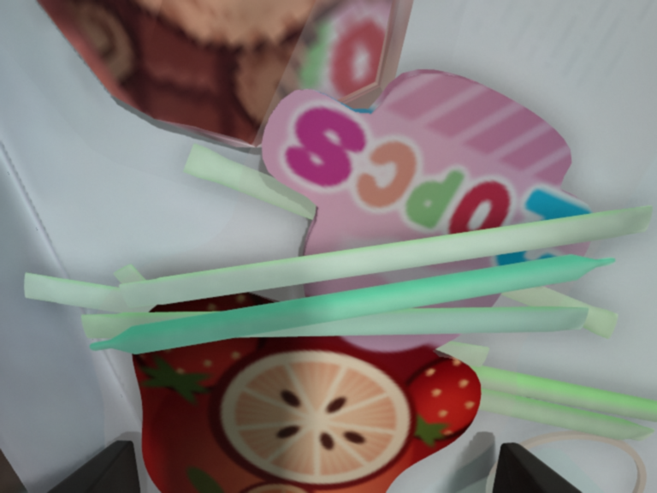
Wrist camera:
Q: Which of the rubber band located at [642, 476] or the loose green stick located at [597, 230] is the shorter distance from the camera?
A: the loose green stick
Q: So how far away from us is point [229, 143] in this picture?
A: 9 centimetres
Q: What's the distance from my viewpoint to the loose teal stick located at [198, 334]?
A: 8 centimetres
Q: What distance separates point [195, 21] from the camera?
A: 8 centimetres
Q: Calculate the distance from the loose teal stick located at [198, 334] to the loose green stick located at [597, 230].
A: 6 centimetres
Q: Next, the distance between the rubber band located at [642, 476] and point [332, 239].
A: 8 centimetres
